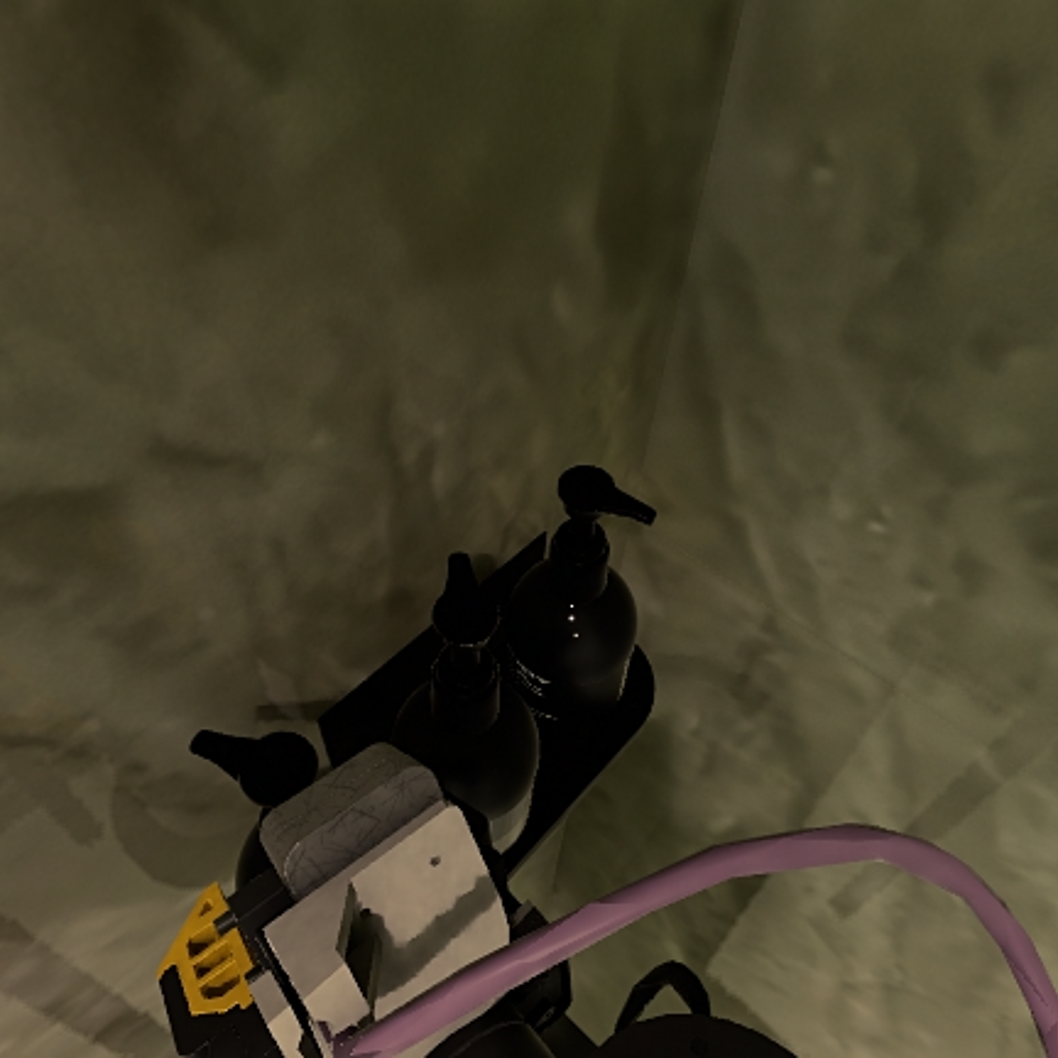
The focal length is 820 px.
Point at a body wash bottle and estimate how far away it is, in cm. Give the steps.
Location: (576, 684)
Endpoints: (507, 639), (631, 653)
Size in the image = √((631 - 507)² + (653 - 639)²) = 125 px
Physical size ≈ 6.2 cm
Depth = focal length × physical size / size in the image = 820 × 6.2 / 125 = 40.7 cm
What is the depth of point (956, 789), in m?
0.476
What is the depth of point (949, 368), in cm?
34.3
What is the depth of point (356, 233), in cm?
23.3
